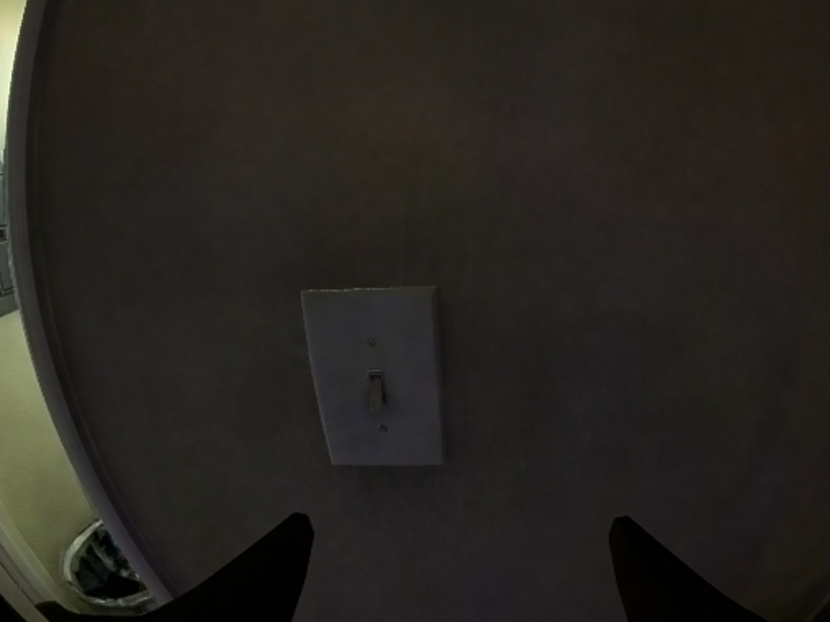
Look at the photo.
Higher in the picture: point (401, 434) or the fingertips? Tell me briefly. In the picture, point (401, 434) appears higher than the fingertips.
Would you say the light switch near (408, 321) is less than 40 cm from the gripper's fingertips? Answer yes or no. Yes
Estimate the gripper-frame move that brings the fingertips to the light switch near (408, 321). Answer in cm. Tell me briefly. Go 3.3 cm left, 1.3 cm up and 13.7 cm forward.
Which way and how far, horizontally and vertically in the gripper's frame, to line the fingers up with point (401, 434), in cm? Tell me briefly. You'd move 4.1 cm left and 6.5 cm down.
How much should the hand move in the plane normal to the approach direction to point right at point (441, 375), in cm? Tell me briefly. The gripper should go 1.5 cm left and 2.3 cm down.
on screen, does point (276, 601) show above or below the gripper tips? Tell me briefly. Point (276, 601) appears below the gripper tips in the image.
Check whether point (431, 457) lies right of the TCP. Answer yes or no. No
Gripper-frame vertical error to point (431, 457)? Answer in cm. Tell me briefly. Shift 8.3 cm down.
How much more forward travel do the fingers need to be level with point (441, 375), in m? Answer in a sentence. The approach depth from the fingertips to point (441, 375) is about 0.140 m.
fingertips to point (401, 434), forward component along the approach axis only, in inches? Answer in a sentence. Depth-wise, along the approach, point (401, 434) lies in front of the fingers by 5.3 in.
